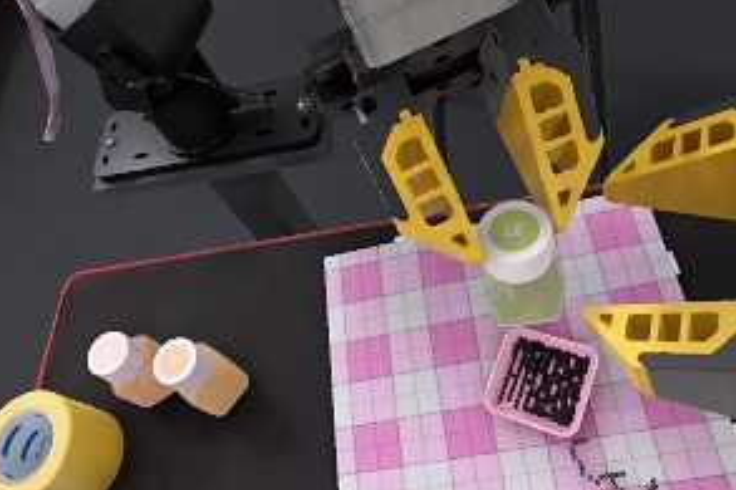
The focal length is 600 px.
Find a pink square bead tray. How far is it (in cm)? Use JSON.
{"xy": [553, 428], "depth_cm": 32.1}
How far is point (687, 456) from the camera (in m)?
0.30
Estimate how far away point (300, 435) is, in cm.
36.6
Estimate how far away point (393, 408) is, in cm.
35.3
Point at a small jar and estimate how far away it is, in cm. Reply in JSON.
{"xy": [513, 312], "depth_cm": 25.7}
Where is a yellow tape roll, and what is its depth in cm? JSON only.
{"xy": [59, 466], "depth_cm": 34.4}
